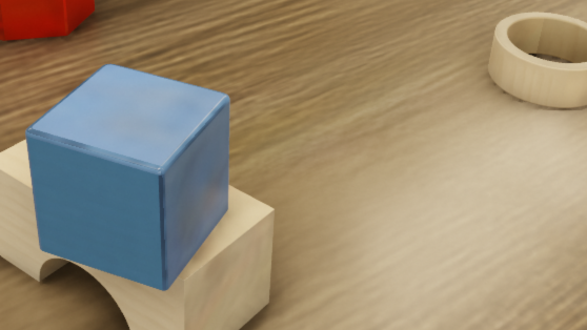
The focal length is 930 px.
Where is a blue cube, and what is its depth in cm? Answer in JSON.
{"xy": [96, 183], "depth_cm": 17.2}
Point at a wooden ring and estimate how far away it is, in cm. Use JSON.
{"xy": [507, 73], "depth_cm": 30.9}
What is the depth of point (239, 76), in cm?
30.9
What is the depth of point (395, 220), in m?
0.251
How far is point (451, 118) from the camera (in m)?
0.297
